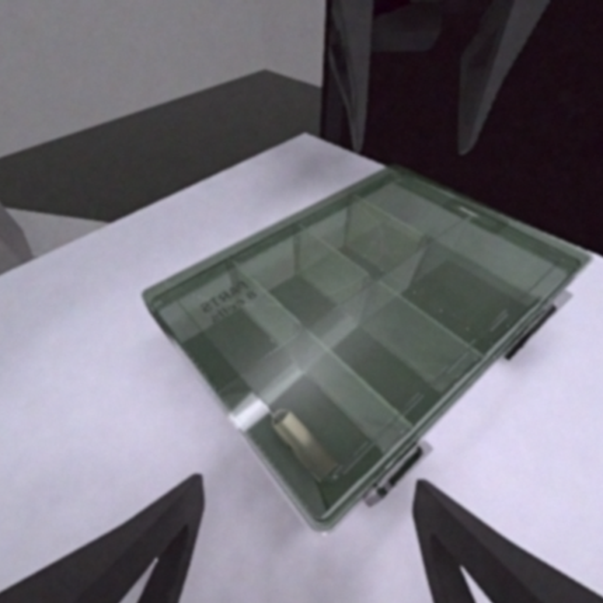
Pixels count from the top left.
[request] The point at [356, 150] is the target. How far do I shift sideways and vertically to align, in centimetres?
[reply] 3.1 centimeters right, 13.5 centimeters up
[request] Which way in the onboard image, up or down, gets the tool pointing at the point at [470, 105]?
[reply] Up
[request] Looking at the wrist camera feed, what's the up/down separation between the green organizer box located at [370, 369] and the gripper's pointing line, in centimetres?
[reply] 2.9 centimeters up
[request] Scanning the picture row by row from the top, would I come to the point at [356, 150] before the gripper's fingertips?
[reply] Yes
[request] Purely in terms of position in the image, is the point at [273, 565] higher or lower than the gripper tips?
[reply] Lower
